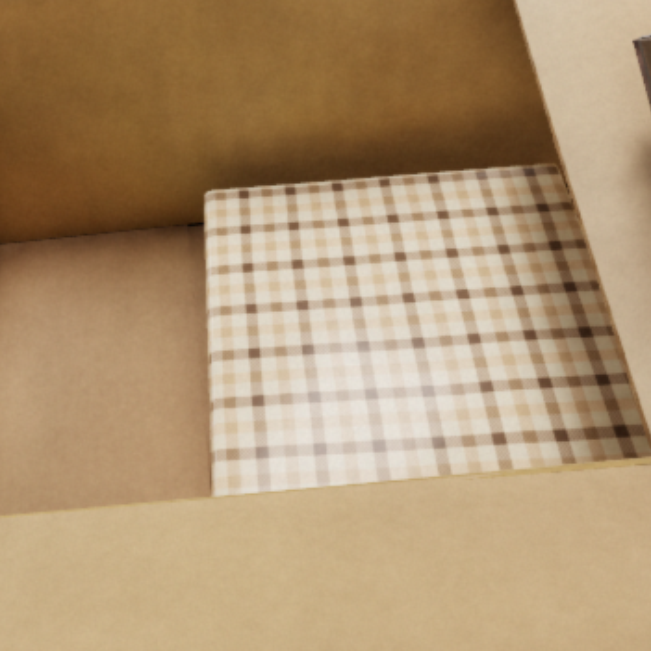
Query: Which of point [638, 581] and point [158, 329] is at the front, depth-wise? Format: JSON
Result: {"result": "point [638, 581]"}
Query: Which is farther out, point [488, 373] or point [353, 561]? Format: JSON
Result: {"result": "point [488, 373]"}
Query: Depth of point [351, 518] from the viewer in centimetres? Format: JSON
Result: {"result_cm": 12.6}
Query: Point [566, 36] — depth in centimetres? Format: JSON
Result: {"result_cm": 20.7}
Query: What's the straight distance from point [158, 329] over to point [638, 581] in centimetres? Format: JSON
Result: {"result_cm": 18.0}
